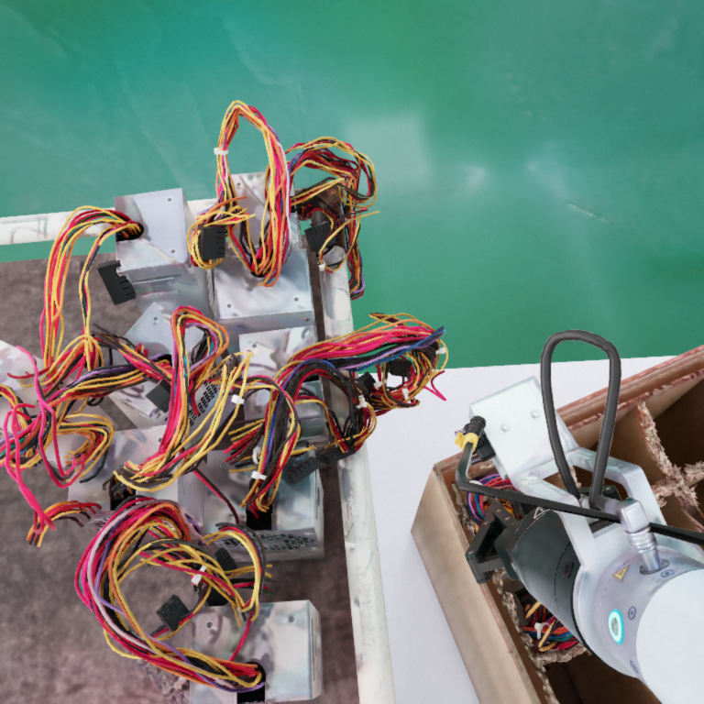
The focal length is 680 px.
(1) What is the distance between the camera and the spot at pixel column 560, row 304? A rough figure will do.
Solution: 5 feet
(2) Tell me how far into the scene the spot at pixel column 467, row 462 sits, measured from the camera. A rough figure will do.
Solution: 1 foot
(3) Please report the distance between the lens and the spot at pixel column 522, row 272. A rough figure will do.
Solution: 5 feet
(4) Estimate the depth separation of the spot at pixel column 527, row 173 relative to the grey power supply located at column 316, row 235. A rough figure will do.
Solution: 4 feet
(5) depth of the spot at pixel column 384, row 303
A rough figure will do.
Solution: 5 feet
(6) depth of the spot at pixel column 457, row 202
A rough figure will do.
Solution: 6 feet
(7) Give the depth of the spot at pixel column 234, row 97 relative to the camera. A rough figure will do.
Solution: 6 feet
